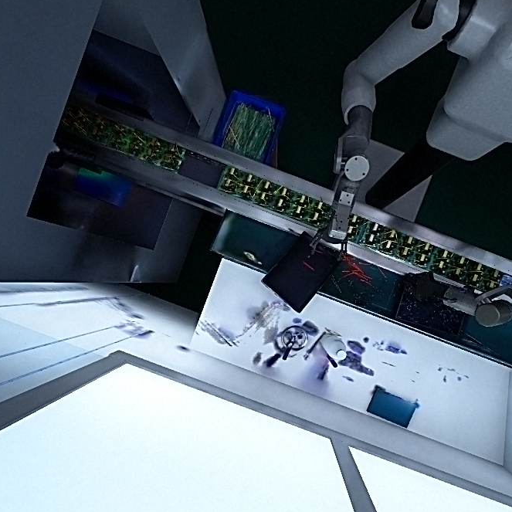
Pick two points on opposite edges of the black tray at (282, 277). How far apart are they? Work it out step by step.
Physical size ≈ 23.9 cm
Opposite edges: (279, 297), (323, 245)
Size in pixels = √((323 - 279)² + (297 - 245)²) = 68 px
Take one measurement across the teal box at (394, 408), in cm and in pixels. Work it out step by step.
Physical size ≈ 17.3 cm
Opposite edges: (371, 399), (412, 416)
Size in pixels = √((412 - 371)² + (416 - 399)²) = 44 px
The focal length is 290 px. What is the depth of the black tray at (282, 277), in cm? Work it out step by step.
Depth = focal length · physical size / size in pixels = 290 · 23.9 / 68 = 101.9 cm
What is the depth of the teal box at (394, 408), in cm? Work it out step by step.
Depth = focal length · physical size / size in pixels = 290 · 17.3 / 44 = 114.0 cm
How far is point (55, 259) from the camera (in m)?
0.78
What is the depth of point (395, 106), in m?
1.81
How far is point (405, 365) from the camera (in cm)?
113.1
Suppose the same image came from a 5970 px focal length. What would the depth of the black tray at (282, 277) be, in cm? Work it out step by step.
Depth = focal length · physical size / size in pixels = 5970 · 23.9 / 68 = 2098.3 cm
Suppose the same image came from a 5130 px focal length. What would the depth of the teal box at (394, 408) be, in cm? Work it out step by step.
Depth = focal length · physical size / size in pixels = 5130 · 17.3 / 44 = 2017.0 cm
